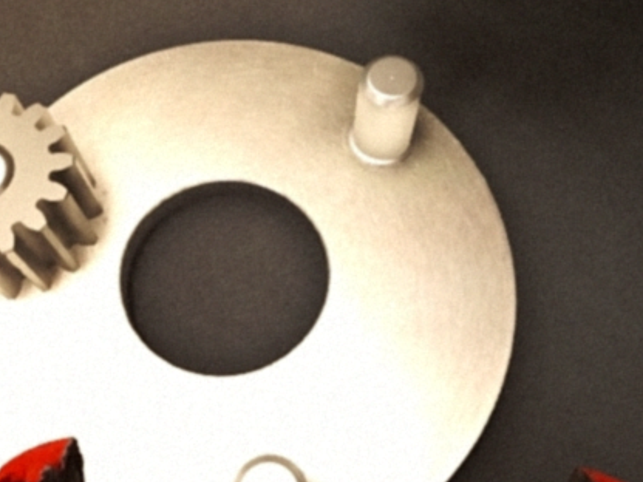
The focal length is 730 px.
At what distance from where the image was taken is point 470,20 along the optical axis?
0.707 ft

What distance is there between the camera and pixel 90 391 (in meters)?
0.162

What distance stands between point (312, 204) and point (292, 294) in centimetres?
2.3

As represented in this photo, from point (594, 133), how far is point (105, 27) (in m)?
0.140

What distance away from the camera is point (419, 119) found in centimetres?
19.3

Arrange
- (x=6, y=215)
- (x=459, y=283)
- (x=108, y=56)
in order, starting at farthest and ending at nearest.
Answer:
(x=108, y=56) → (x=459, y=283) → (x=6, y=215)

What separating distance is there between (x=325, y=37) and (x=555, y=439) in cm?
12.3

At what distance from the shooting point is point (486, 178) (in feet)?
0.641

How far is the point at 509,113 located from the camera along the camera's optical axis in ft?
0.667

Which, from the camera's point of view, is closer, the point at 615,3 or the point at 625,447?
the point at 625,447

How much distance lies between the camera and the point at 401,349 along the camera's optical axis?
16.8cm

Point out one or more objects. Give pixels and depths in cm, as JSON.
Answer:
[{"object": "silver carrier plate", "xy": [394, 289], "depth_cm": 17.4}]

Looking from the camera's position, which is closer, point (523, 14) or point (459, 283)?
point (459, 283)

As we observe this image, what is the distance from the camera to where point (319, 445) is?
15.9cm

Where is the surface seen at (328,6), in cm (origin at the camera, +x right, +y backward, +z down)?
(0.2, -21.7, -6.8)

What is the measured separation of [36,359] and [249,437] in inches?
2.10

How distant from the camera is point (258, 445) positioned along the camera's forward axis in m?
0.159

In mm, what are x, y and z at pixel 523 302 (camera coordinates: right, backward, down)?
(48, -182, 15)
